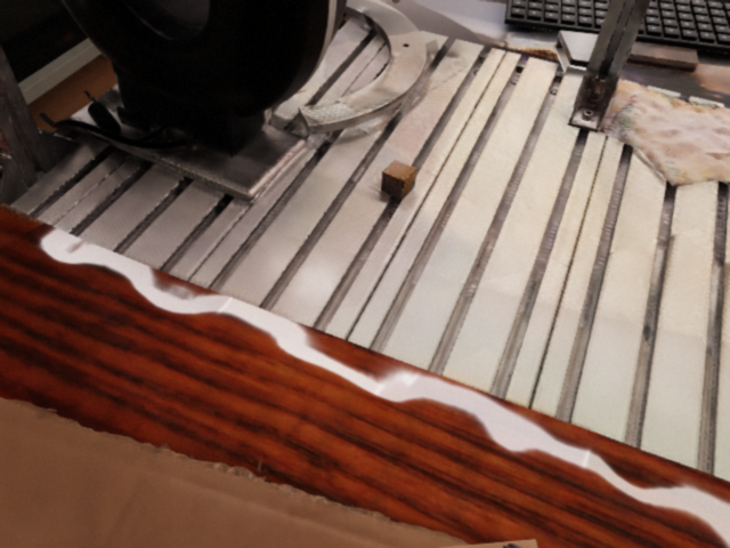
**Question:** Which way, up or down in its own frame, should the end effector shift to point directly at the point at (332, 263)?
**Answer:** Move the gripper down.

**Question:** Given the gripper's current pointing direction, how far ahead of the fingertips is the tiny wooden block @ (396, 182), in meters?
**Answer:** The tiny wooden block @ (396, 182): 0.342m.

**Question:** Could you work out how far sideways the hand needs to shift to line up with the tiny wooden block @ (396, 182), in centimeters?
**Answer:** About 1.8cm right, I think.

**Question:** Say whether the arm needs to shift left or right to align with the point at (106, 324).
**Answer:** Left, judging by the image.

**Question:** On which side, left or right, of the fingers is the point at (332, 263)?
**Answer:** Left, no doubt.

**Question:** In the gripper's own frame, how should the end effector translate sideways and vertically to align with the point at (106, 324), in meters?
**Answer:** You'd move 0.172m left and 0.064m down.

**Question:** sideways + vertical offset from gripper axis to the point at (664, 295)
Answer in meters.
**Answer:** Move the gripper 0.204m right and 0.062m down.

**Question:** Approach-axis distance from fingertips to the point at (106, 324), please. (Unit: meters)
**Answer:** Estimated 0.228m.

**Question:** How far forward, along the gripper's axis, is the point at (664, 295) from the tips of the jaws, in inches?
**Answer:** I'd say 10.5in.

